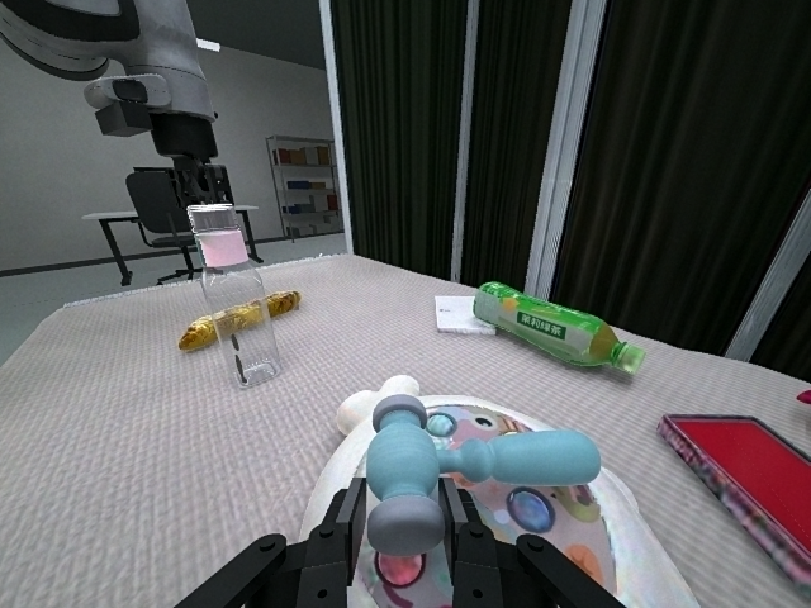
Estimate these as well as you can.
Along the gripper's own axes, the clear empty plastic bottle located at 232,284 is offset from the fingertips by 182 millimetres to the left, 134 millimetres up and 149 millimetres forward.
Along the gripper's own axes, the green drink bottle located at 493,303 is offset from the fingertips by 135 millimetres to the right, 127 millimetres up and 278 millimetres forward.
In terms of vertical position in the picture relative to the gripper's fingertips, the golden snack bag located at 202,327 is further up.
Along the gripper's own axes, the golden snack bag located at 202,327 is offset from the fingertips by 308 millimetres to the left, 91 millimetres up and 284 millimetres forward.
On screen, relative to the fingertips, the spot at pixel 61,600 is lower.
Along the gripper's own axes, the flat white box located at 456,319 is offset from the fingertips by 89 millimetres to the right, 105 millimetres up and 333 millimetres forward.
